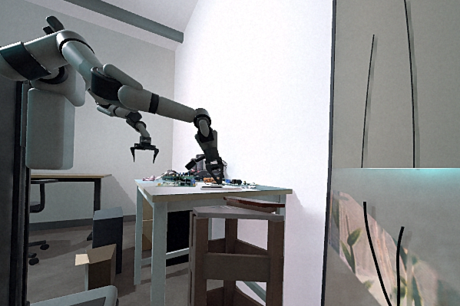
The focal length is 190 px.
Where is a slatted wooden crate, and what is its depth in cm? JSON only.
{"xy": [209, 262], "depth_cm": 52.1}
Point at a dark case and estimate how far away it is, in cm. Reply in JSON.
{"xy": [108, 225], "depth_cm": 140.2}
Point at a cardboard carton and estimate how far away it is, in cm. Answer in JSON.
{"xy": [94, 262], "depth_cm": 113.7}
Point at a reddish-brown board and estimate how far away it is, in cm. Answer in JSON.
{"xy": [239, 199], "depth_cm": 61.4}
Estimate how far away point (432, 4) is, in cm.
45.9
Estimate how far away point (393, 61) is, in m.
0.524
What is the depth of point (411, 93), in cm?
49.0
